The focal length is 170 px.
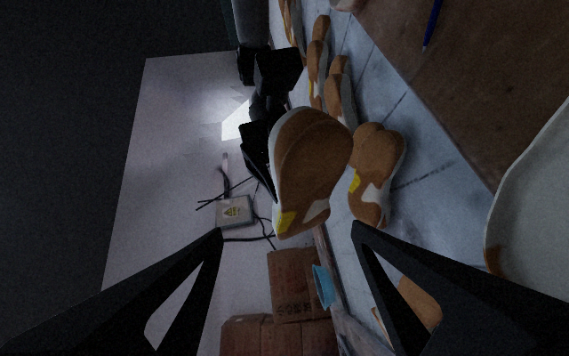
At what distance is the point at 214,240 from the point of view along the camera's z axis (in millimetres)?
99

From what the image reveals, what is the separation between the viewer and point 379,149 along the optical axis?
316 millimetres

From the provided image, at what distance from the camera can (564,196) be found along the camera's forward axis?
4.53 inches

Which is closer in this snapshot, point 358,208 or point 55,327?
point 55,327

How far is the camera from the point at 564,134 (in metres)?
0.11

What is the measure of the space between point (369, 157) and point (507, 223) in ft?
0.70

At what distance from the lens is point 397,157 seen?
0.29m

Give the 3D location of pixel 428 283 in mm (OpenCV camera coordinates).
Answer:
(48, 35, 56)

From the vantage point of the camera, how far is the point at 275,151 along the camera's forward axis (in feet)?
0.47

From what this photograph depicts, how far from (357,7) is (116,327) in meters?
0.46

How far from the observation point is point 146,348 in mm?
51

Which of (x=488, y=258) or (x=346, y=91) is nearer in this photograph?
(x=488, y=258)

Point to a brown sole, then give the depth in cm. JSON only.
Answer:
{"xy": [370, 185], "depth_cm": 36.3}

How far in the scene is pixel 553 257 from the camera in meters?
0.12

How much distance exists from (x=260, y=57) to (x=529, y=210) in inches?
9.86

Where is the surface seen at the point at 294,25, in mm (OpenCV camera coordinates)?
(45, -673, 738)

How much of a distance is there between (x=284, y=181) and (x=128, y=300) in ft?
0.37

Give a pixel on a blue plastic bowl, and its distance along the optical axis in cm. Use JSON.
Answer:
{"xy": [324, 290], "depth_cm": 88.1}

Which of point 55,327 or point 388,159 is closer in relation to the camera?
point 55,327
